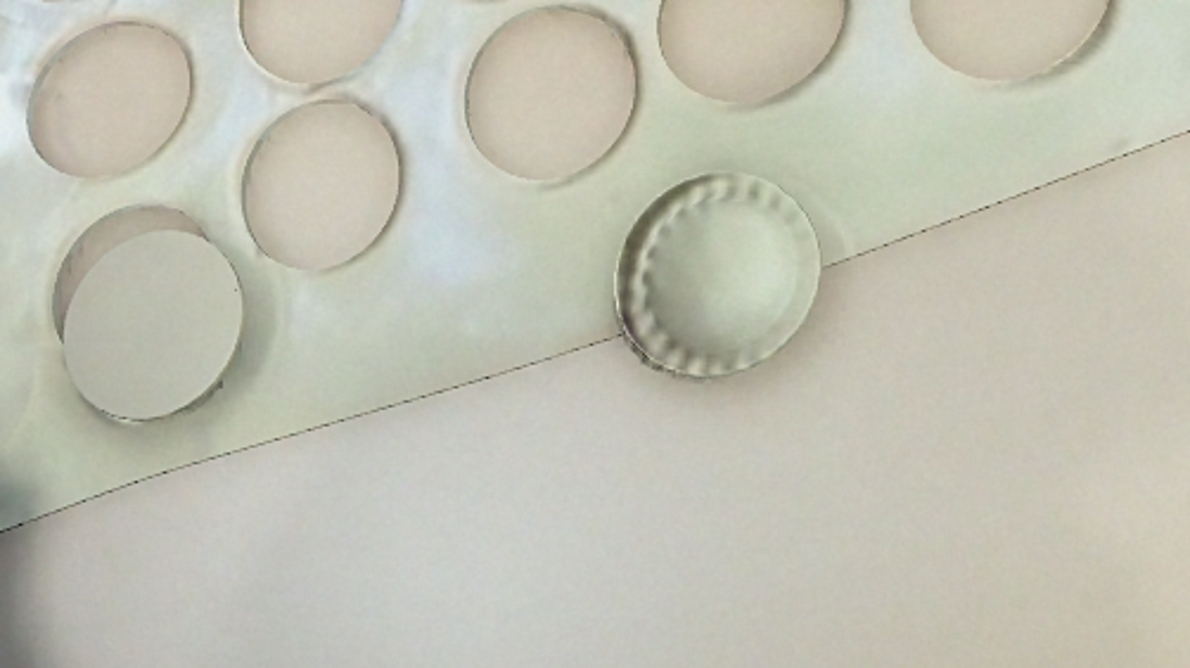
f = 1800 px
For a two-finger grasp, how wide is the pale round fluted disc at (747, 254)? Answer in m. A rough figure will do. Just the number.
0.05
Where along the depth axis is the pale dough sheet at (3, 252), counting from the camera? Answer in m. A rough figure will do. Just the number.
0.44
